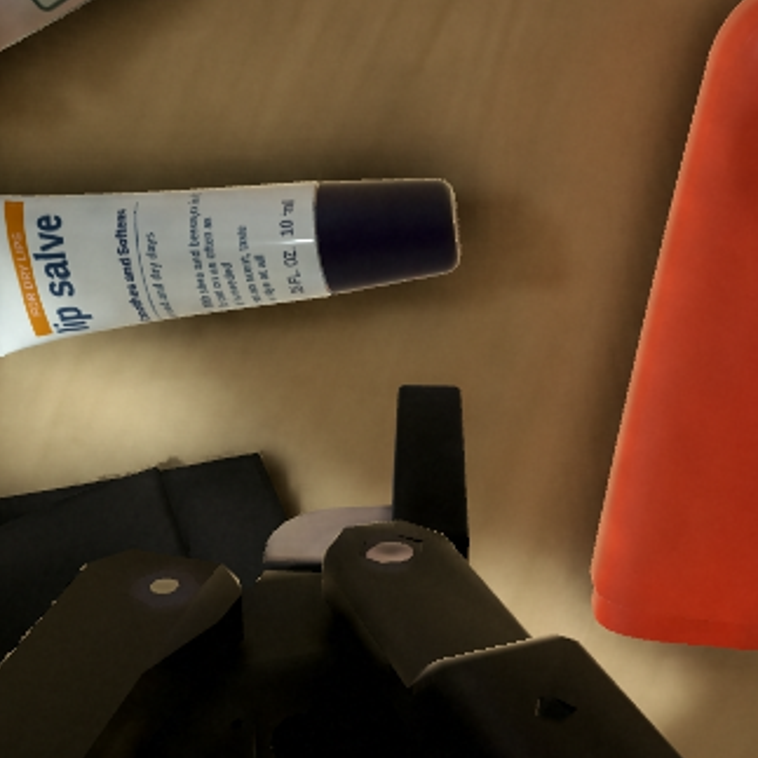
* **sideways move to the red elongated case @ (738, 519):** 21 millimetres to the right
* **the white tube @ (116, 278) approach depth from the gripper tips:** 61 millimetres
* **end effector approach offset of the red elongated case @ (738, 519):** 59 millimetres
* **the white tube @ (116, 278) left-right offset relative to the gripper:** 82 millimetres to the left
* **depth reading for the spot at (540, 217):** 239 millimetres
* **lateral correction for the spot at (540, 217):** 13 millimetres to the left
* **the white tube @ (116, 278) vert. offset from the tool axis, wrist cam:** 4 millimetres up
